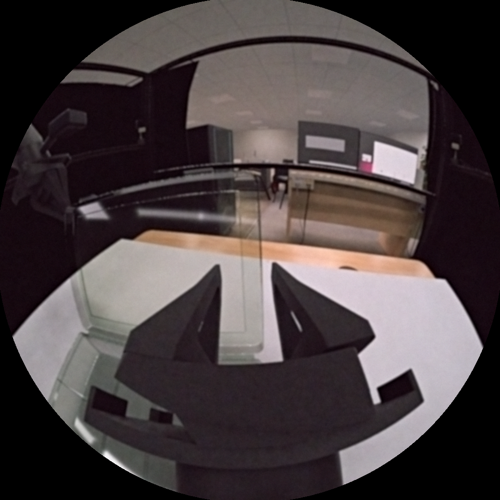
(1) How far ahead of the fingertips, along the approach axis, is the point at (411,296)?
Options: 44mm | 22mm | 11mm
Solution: 11mm
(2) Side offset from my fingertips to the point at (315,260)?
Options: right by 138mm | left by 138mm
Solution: right by 138mm
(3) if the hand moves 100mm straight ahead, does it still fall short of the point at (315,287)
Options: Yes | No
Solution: No
